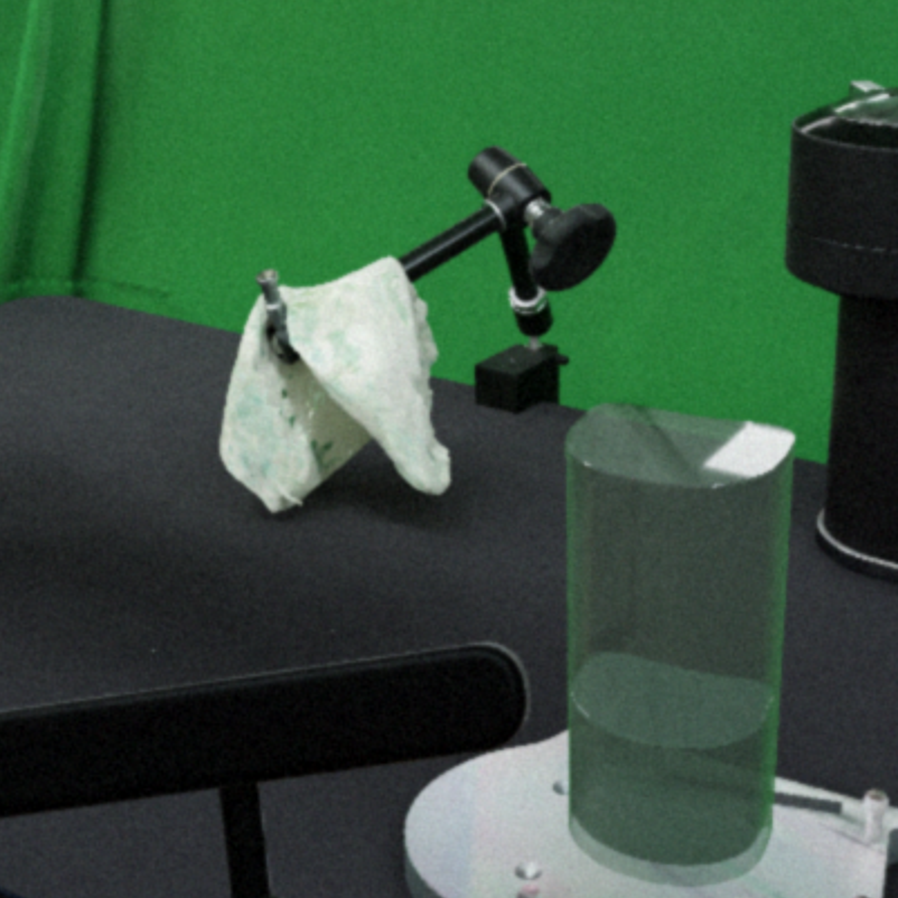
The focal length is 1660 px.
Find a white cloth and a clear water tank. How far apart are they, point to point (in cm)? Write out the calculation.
White cloth: pixel (370, 357), depth ≈ 112.9 cm
Clear water tank: pixel (706, 616), depth ≈ 71.7 cm
Difference in the image plane ≈ 21.2 cm
Depth difference = 112.9 - 71.7 = 41.2 cm
Total distance = √(difference in the image plane² + depth difference²) = √(21.2² + 41.2²) = 46.3 cm
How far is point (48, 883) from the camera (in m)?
0.812
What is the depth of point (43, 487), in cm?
124.9
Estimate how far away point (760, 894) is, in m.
0.769
